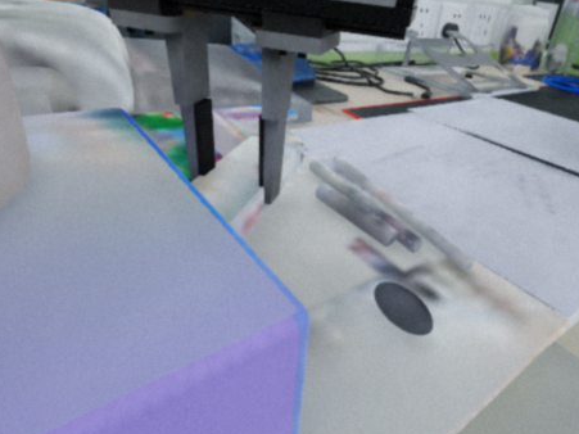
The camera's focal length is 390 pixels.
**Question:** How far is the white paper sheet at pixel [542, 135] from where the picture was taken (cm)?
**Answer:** 43.4 cm

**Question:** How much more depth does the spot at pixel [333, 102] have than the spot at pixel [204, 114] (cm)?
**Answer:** 30.6 cm

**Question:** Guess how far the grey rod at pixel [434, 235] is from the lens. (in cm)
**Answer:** 22.7 cm

